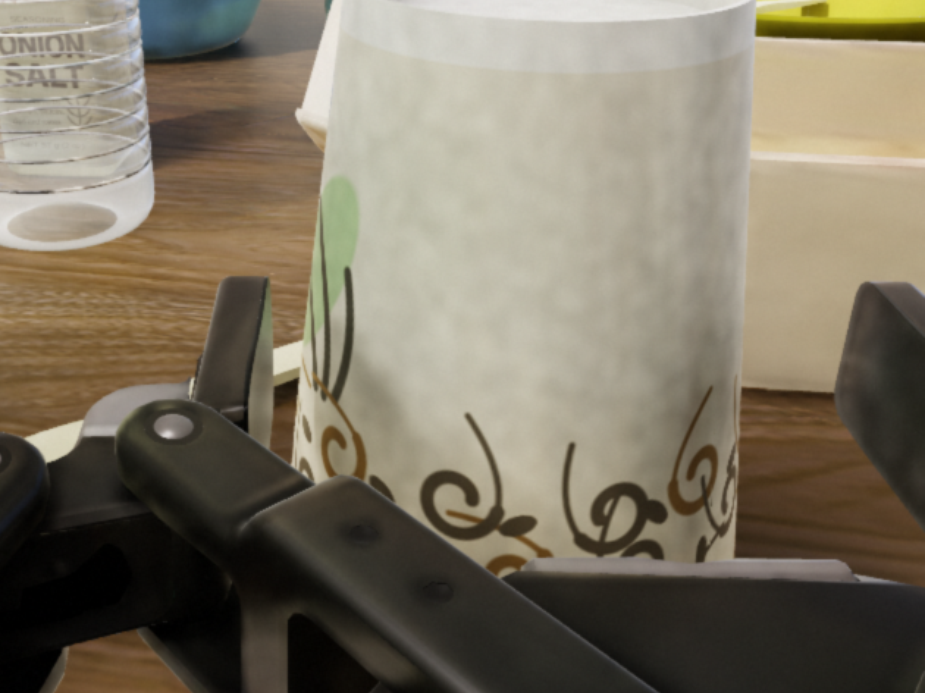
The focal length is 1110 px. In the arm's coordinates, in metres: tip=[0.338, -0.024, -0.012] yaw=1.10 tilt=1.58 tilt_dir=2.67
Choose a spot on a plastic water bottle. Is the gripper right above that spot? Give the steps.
Plastic water bottle: at (66, 84)
Going straight down, the gripper lands at: (515, 637)
Error right in the image ≈ -0.113 m
Error up in the image ≈ 0.175 m
Image right, in the arm's axes = (cos(yaw), sin(yaw)) = (cos(1.10), sin(1.10)) = (0.454, 0.891)
Image up, in the arm's axes = (-sin(yaw), cos(yaw)) = (-0.891, 0.454)
Move = error right × image right + error up × image up = -0.113 × (0.454, 0.891) + 0.175 × (-0.891, 0.454) = (-0.207, -0.021) m
Goal = tip + move = (0.338, -0.024) + (-0.207, -0.021) = (0.131, -0.045) m
Distance to move = √((-0.207)² + (-0.021)²) = 0.208 m
Lined up (within 0.02 m)? 0.208 ≥ 0.02, so no
